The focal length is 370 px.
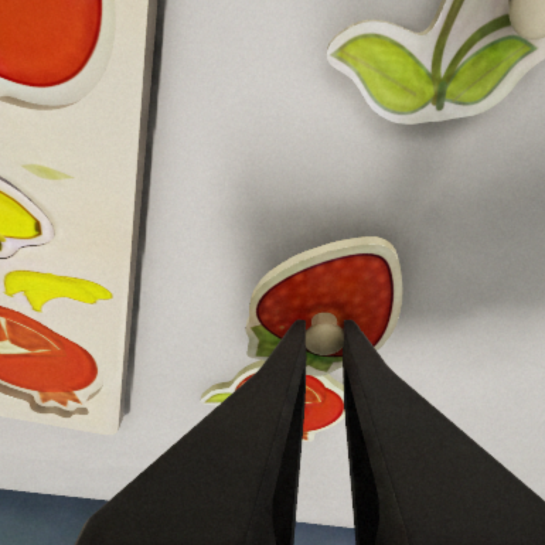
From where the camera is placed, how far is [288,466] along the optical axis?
9.2 centimetres

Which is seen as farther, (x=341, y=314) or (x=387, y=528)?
(x=341, y=314)

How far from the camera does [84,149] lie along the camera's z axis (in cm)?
10.2

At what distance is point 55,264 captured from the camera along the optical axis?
0.13 m

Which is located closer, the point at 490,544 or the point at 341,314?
the point at 490,544

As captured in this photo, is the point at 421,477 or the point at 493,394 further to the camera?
the point at 493,394

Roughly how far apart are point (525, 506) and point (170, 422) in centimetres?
19.0

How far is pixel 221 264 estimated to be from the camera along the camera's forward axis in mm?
131

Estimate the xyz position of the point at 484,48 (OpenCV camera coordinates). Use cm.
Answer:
(4.7, -4.9, 7.7)

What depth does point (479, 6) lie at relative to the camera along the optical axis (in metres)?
0.07

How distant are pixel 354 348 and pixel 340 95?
0.06 m

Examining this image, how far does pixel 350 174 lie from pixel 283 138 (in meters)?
0.02

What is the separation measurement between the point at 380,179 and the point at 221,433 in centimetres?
7.8

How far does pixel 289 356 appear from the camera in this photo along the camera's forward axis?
0.09m

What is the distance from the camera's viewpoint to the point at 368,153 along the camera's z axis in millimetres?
99

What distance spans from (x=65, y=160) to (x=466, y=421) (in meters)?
0.20

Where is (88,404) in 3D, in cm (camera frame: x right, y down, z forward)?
(-7.8, 5.9, 17.9)

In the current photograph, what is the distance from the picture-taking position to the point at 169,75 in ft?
0.31

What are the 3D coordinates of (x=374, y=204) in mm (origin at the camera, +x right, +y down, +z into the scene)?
(32, -20, 109)

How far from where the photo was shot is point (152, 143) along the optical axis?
107mm

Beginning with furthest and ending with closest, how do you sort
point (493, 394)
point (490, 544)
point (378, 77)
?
1. point (493, 394)
2. point (378, 77)
3. point (490, 544)

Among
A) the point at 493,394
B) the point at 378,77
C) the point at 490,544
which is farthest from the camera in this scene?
the point at 493,394

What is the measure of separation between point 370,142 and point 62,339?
13.4 cm
